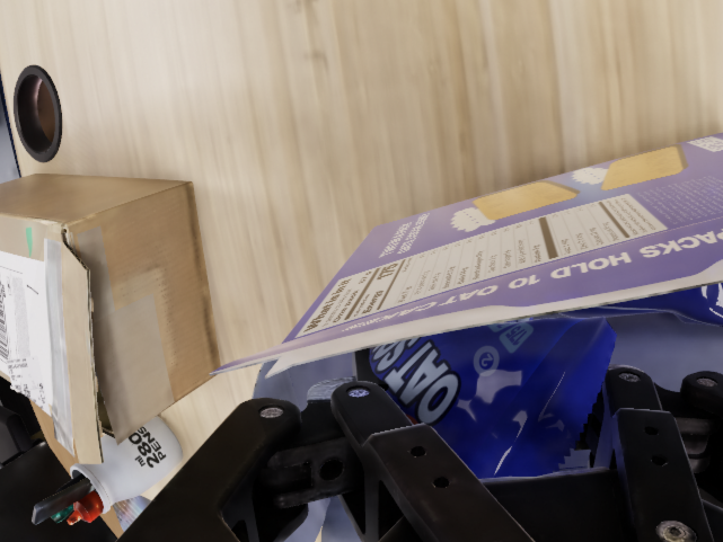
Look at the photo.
In this image, the point at (x=195, y=238) is behind the brown cardboard box at (x=78, y=355) by roughly 0.087 m.
As the crow flies, the point at (x=195, y=238) to the brown cardboard box at (x=78, y=355) is 0.126 m.
Of the point at (x=535, y=336) and the point at (x=361, y=266), the more distant from the viewpoint is the point at (x=361, y=266).
